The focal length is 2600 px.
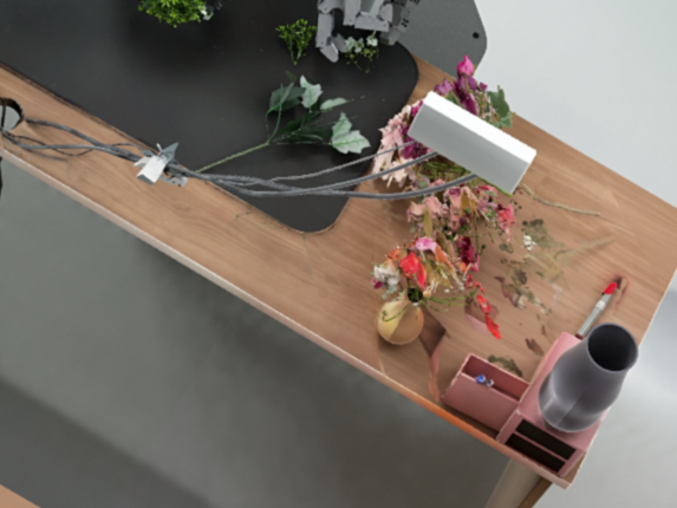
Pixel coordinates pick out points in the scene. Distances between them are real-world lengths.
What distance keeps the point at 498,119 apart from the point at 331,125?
250 mm

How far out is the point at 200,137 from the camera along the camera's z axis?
12.625ft

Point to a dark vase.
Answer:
(580, 397)

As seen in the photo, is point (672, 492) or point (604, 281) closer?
point (604, 281)

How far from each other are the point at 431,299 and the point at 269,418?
89.5 centimetres

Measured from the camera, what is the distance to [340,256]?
3.820 metres

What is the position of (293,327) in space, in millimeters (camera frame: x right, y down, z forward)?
(-65, 107, 3772)

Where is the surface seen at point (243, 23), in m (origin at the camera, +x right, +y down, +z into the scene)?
(-0.144, -0.352, 3.950)

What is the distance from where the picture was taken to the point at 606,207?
12.984 feet

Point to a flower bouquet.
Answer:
(460, 200)

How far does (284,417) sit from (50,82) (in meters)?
0.922

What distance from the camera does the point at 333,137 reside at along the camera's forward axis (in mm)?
3855

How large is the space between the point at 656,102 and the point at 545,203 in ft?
3.753

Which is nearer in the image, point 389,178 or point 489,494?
point 389,178

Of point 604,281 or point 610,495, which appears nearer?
point 604,281

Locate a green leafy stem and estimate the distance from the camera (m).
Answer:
(345,143), 3.847 m

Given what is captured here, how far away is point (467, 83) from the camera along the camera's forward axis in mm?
3801

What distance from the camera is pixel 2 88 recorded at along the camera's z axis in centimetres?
381.6

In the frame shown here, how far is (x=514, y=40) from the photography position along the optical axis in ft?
16.219

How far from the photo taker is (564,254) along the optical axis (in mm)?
3905
